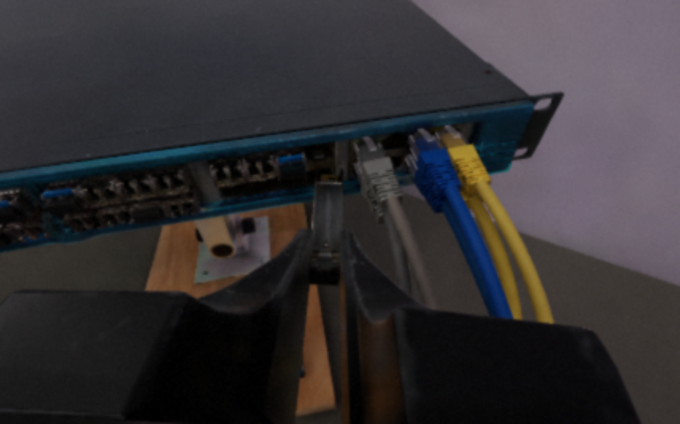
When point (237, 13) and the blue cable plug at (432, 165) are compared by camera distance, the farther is point (237, 13).
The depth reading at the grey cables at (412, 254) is 134mm.
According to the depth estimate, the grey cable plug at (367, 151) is 159mm from the camera.
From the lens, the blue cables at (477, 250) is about 134mm away.
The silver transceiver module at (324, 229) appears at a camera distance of 148mm.
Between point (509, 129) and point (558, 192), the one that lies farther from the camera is point (558, 192).
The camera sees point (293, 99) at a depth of 168mm.
